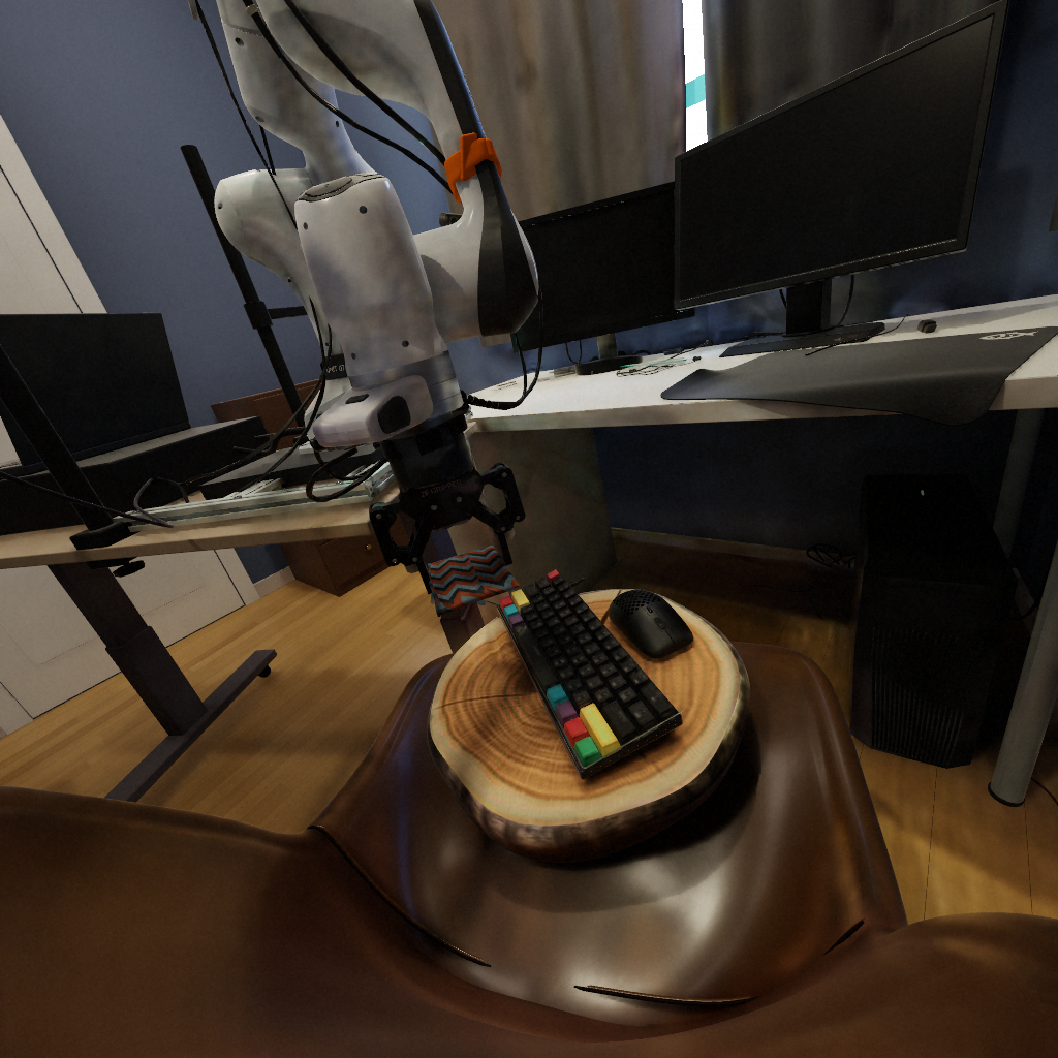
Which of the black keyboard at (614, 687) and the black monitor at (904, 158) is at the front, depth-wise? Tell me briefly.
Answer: The black keyboard, I think.
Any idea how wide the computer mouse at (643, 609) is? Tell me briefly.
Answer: Probably around 63 millimetres.
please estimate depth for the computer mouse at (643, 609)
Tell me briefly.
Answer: Roughly 524 millimetres from the viewpoint.
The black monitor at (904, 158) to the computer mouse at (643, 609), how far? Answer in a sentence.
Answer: My estimate is 981 millimetres.
